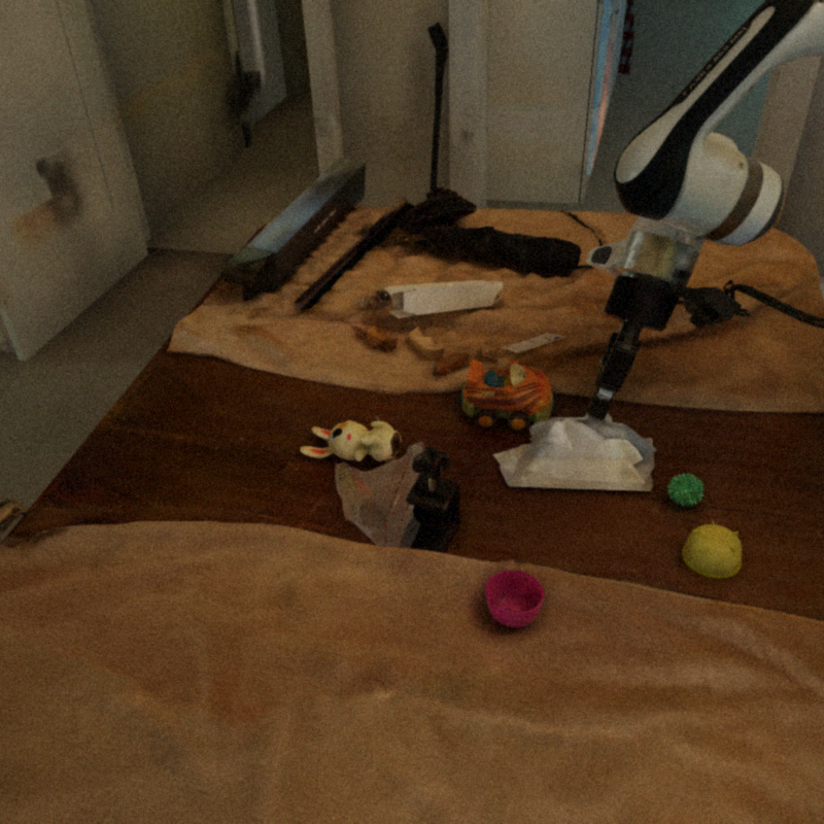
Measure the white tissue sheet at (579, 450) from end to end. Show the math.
Actual size ≈ 17.2 cm
Edge pixels: (512, 448), (653, 453)
Apparent size = √((653 - 512)² + (453 - 448)²) = 141 px
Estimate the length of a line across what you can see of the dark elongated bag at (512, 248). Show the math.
Actual size ≈ 28.2 cm
Edge pixels: (419, 230), (578, 261)
Apparent size = √((578 - 419)² + (261 - 230)²) = 162 px
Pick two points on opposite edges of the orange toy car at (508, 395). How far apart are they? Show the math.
Actual size ≈ 12.4 cm
Edge pixels: (459, 395), (552, 395)
Apparent size = 552 - 459 = 93 px
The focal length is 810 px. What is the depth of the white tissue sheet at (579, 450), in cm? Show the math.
Depth = focal length · actual size / apparent size = 810 · 17.2 / 141 = 98.8 cm
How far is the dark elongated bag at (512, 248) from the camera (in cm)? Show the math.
Depth = focal length · actual size / apparent size = 810 · 28.2 / 162 = 141.0 cm
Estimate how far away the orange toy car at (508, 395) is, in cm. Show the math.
Depth = focal length · actual size / apparent size = 810 · 12.4 / 93 = 108.0 cm
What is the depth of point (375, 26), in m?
2.503
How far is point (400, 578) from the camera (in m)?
0.893
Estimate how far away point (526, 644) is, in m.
0.827
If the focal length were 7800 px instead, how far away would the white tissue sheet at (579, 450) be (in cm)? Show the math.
Depth = focal length · actual size / apparent size = 7800 · 17.2 / 141 = 951.5 cm
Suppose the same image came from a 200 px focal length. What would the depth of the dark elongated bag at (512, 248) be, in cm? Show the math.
Depth = focal length · actual size / apparent size = 200 · 28.2 / 162 = 34.8 cm
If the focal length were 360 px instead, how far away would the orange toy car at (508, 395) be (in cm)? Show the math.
Depth = focal length · actual size / apparent size = 360 · 12.4 / 93 = 48.0 cm
